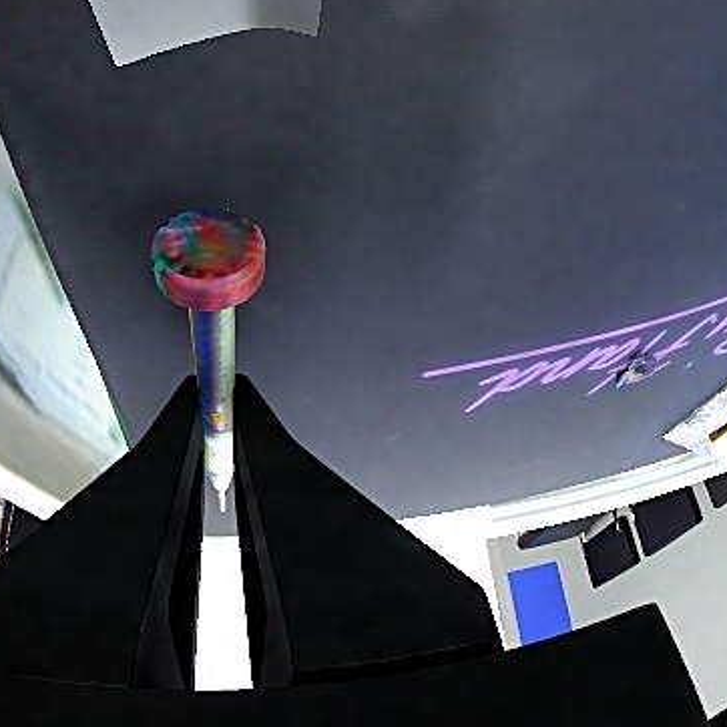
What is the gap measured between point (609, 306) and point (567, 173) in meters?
0.055

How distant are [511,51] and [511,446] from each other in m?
0.154

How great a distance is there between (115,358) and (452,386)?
0.095 m

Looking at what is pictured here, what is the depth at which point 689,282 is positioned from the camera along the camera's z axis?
0.491 feet

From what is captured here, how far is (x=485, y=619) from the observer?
0.047 m

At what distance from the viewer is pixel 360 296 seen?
0.123 meters

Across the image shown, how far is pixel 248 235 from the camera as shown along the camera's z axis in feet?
0.238

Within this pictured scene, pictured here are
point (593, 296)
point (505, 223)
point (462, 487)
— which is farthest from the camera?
point (462, 487)

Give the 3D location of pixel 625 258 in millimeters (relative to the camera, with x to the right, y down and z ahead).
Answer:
(70, -24, 133)

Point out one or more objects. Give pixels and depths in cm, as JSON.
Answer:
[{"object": "screwdriver", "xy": [211, 286], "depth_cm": 6.7}]

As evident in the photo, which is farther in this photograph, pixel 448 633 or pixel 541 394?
pixel 541 394

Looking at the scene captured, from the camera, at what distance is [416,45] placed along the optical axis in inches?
3.07

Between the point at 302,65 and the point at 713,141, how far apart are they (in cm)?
10.0

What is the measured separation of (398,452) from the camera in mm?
192

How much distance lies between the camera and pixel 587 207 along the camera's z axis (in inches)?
4.56

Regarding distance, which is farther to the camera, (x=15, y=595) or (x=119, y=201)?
(x=119, y=201)

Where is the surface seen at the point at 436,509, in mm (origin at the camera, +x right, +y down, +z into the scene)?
(36, 67, 249)

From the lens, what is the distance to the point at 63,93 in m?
0.069
